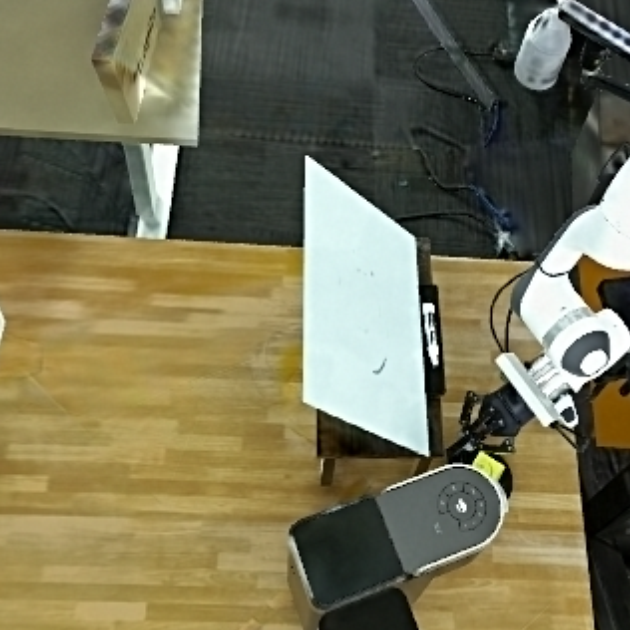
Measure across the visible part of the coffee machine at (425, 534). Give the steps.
Real size: about 34.3 cm
Opposite edges: (289, 587), (508, 503)
Size in pixels = sqrt((508 - 289)^2 + (587 - 503)^2) = 235 px
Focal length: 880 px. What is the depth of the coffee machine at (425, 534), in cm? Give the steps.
Distance = focal length * real size / size in pixels = 880 * 34.3 / 235 = 128.4 cm
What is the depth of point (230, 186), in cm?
269.7
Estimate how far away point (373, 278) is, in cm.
137.7
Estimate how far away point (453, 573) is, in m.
1.463
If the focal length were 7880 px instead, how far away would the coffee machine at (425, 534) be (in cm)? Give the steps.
Distance = focal length * real size / size in pixels = 7880 * 34.3 / 235 = 1150.1 cm
